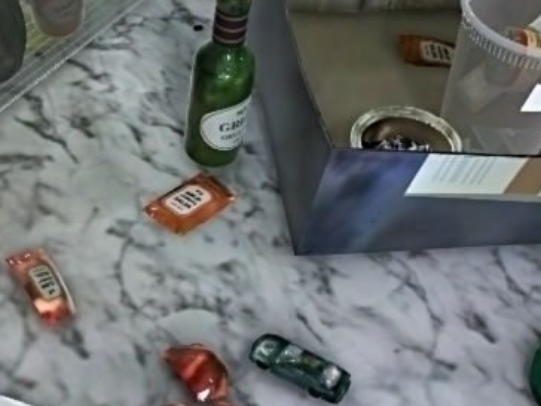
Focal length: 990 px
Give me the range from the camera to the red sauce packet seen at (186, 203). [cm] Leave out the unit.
79.1
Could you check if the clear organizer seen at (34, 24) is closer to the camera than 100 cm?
yes
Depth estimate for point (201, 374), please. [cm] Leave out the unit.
67.0
